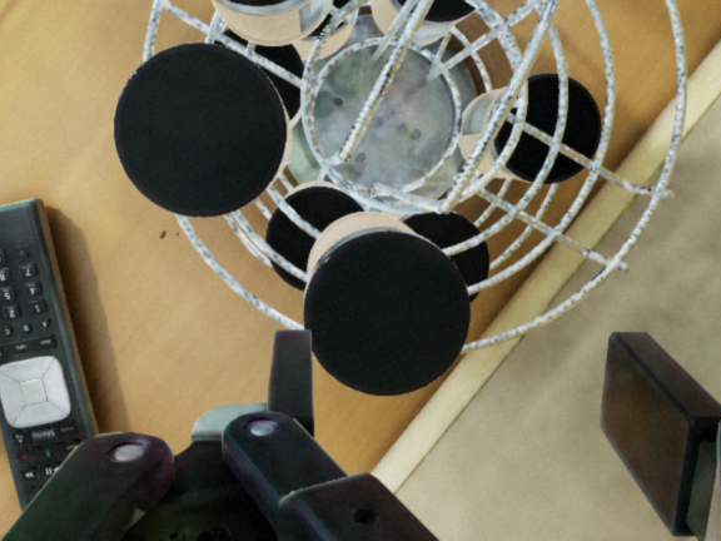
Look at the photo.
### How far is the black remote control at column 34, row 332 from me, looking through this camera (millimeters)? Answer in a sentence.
The black remote control at column 34, row 332 sits 432 mm from the camera.

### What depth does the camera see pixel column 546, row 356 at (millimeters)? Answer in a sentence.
The range from the camera to pixel column 546, row 356 is 390 mm.

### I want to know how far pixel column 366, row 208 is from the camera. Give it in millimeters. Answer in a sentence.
The camera is separated from pixel column 366, row 208 by 444 mm.

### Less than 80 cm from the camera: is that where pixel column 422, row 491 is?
Yes

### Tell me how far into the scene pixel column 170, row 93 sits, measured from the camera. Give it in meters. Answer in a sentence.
The distance between the lens and pixel column 170, row 93 is 0.216 m.

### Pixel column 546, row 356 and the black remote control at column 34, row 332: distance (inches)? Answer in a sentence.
Measured point to point, pixel column 546, row 356 and the black remote control at column 34, row 332 are 10.0 in apart.

